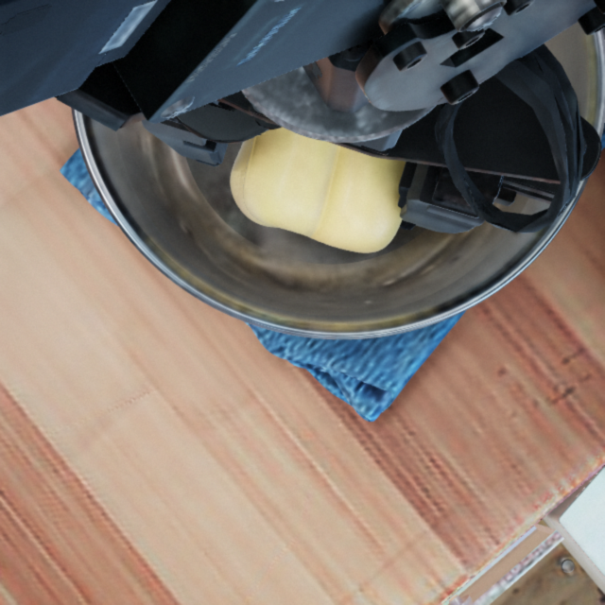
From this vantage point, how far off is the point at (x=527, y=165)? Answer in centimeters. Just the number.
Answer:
24.7
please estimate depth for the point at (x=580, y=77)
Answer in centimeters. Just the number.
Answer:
30.4
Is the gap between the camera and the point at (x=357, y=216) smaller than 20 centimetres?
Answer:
No.
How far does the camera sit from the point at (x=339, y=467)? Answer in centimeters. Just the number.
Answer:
34.0
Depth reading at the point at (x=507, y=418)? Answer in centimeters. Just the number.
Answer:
34.2
